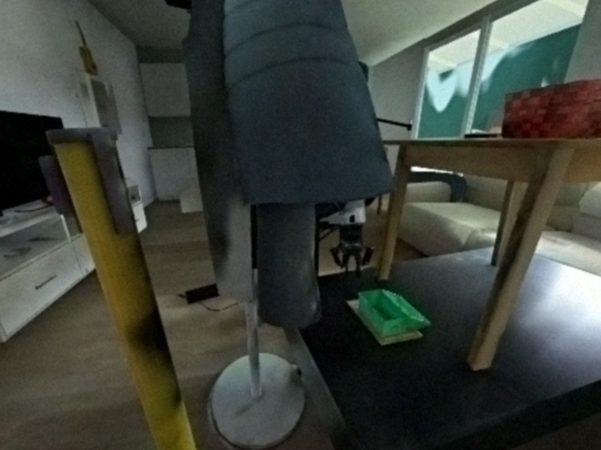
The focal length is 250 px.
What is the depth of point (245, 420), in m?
0.87
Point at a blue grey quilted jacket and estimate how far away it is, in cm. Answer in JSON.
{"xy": [274, 88], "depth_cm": 44.2}
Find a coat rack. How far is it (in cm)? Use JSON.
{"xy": [254, 420], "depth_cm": 86.8}
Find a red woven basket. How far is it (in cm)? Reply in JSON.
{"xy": [574, 101], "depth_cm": 40.6}
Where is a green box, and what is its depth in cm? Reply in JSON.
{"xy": [375, 307], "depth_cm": 81.6}
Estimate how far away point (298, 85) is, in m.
0.43
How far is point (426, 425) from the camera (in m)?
0.49
